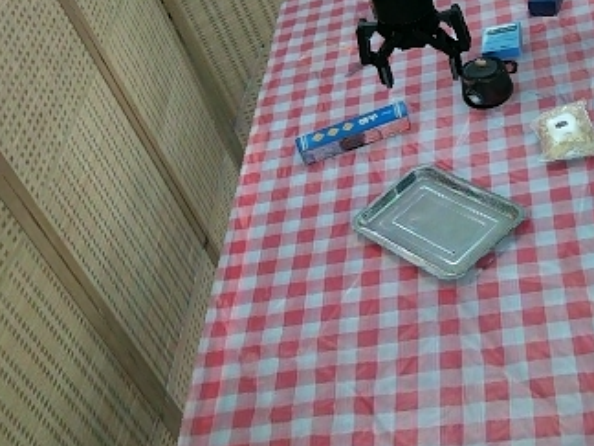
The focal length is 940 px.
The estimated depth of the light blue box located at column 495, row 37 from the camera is 6.0 ft.
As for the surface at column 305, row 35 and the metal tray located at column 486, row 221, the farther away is the surface at column 305, row 35.
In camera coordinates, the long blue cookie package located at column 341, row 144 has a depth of 5.7 ft.
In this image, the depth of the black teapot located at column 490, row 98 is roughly 5.5 ft.
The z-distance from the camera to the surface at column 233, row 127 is 8.9 ft.
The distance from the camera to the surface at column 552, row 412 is 3.9 ft.
